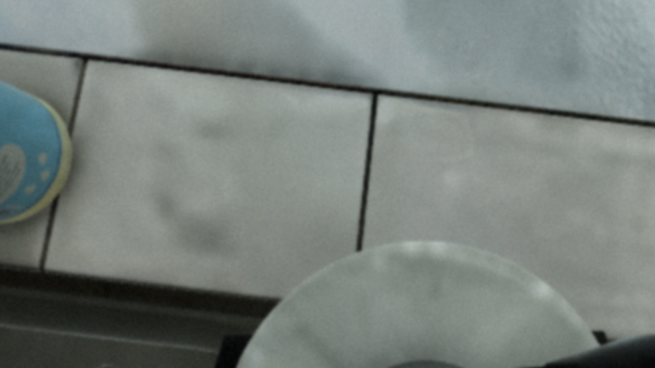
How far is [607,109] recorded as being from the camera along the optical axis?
1.160ft

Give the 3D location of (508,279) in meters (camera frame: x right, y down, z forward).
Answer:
(0.028, 0.014, 0.108)

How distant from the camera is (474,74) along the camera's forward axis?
0.362m

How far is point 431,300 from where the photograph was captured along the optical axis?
0.353 ft

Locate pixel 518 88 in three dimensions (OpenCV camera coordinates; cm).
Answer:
(9.7, -4.8, 35.9)

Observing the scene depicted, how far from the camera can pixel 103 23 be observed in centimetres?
38.4

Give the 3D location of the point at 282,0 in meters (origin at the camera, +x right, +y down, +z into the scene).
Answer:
(-0.022, -0.094, 0.376)

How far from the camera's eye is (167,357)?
2.311 ft

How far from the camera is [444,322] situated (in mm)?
107

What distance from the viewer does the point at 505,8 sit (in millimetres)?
364

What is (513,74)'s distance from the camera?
36.0 cm

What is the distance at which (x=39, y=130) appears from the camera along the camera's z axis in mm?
344
